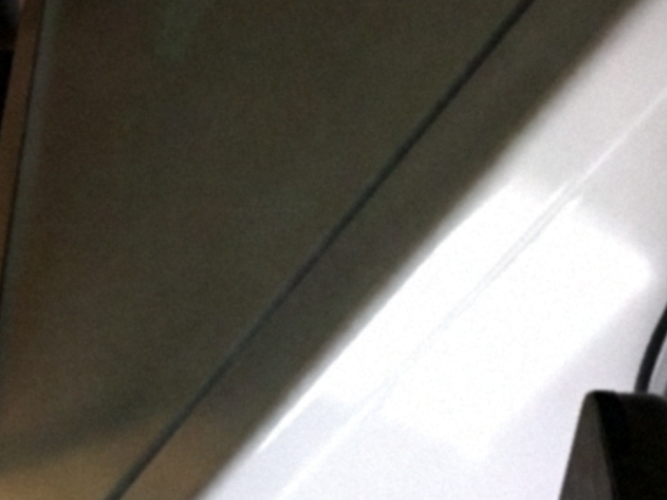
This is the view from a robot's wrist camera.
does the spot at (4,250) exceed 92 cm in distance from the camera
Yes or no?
no
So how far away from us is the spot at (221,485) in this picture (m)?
0.350 m
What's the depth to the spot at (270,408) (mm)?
337 mm
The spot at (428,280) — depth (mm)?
309 mm
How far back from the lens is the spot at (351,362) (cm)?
32.4 cm
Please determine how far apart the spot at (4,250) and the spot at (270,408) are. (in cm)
38.4 cm
